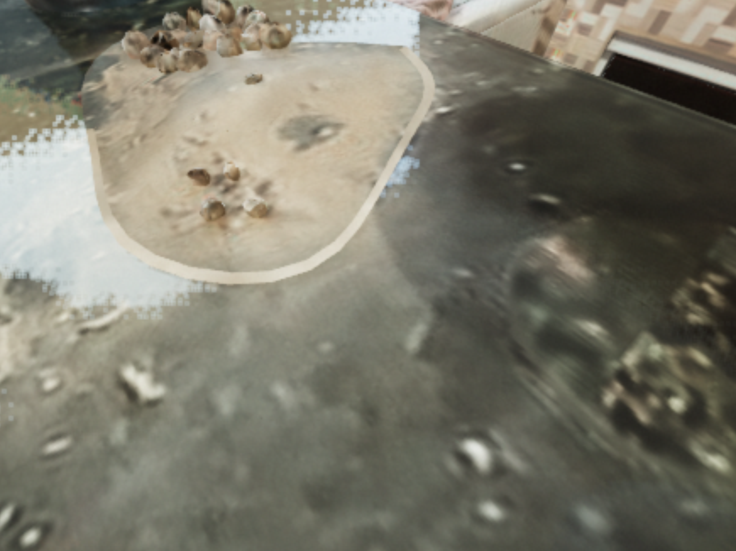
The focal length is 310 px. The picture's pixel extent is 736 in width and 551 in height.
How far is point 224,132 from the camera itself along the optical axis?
3.47 inches

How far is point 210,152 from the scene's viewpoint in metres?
0.084

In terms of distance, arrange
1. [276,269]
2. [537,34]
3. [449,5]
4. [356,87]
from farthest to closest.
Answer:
1. [537,34]
2. [449,5]
3. [356,87]
4. [276,269]

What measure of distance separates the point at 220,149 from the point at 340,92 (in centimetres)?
4.3

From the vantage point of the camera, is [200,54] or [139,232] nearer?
[139,232]

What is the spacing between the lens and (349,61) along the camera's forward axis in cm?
11.7

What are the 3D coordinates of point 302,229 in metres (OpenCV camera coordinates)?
(-0.017, -0.014, 0.074)

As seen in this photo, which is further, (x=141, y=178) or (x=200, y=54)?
(x=200, y=54)

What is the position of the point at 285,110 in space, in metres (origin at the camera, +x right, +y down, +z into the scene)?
(-0.026, -0.052, 0.095)

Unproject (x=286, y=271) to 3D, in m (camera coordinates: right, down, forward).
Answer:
(-0.019, -0.003, 0.068)

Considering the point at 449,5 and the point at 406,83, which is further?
the point at 449,5

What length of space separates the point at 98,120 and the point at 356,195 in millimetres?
92

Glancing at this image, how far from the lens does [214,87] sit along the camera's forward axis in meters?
0.100

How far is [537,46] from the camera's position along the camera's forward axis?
2.290ft

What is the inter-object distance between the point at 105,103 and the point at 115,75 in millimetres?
20

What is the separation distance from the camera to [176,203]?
77 mm

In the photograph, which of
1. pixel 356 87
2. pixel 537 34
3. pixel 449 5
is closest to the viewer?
pixel 356 87

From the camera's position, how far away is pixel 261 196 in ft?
0.256

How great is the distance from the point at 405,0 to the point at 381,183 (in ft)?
2.001

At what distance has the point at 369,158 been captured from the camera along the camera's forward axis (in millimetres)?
90

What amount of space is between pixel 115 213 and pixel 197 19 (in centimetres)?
10.6

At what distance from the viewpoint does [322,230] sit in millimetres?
74

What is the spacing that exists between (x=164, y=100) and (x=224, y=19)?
6.5 cm
